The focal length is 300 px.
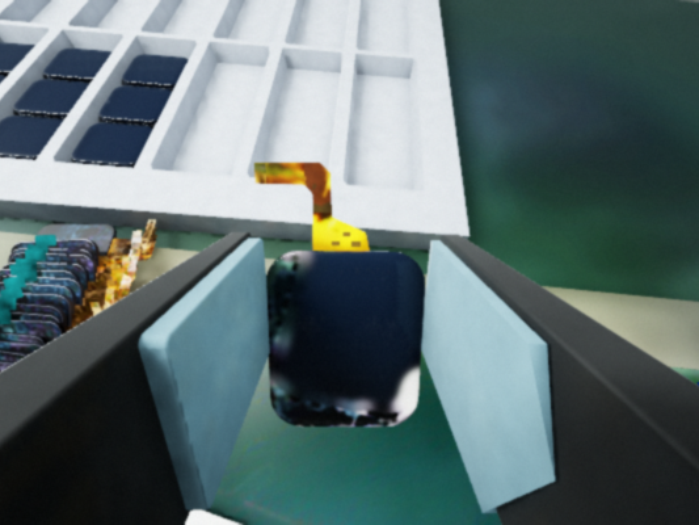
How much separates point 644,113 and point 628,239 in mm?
153

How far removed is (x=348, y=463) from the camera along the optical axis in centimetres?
13.7

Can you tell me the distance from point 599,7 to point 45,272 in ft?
1.93

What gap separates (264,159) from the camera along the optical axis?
21.7 cm

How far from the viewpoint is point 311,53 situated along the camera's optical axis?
25.5 cm

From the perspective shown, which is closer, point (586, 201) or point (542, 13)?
point (586, 201)

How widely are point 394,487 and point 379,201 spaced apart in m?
0.15

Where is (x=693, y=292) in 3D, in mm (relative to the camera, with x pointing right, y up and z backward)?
(224, -19, -192)

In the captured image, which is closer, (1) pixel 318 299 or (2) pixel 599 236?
(1) pixel 318 299

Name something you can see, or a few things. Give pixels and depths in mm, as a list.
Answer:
- dark screens [123,131]: 209 mm

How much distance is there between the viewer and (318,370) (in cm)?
7.3

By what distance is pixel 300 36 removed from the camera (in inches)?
11.34

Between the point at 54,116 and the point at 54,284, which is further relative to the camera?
the point at 54,116

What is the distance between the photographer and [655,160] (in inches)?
9.60

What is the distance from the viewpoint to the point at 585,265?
0.20 metres

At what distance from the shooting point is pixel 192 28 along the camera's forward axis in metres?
0.29

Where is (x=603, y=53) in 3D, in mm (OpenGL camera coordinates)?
(268, 221, -311)

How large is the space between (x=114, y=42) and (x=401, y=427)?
37.3cm
